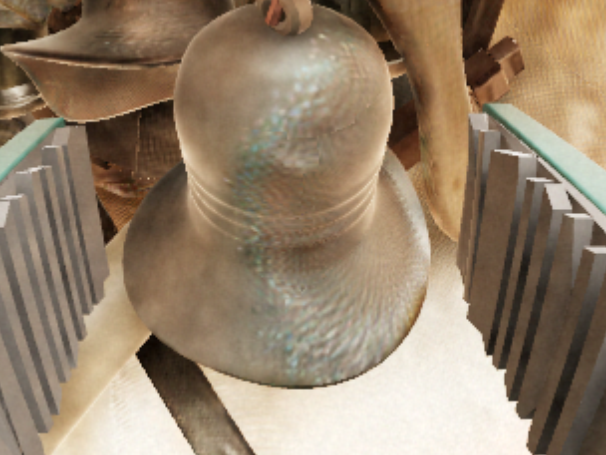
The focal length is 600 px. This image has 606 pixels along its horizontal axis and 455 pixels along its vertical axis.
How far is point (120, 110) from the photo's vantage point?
0.18 metres

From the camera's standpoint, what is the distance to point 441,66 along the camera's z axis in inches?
5.23

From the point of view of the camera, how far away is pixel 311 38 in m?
0.10

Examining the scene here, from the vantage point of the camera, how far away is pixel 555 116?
0.555ft

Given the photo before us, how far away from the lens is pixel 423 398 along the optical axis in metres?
0.17

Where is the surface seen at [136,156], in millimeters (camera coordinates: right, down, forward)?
(-57, -25, 201)

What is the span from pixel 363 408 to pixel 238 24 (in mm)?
119

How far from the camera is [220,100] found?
98 millimetres

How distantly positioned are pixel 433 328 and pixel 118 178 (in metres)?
0.13

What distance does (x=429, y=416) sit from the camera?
16.4 cm

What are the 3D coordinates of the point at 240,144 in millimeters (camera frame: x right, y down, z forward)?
(-10, -14, 100)

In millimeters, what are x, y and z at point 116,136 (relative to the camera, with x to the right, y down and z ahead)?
(-64, -32, 200)

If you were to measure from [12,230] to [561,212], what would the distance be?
0.05 m

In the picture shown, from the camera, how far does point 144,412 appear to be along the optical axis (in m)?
0.18

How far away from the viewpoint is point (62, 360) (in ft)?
0.20
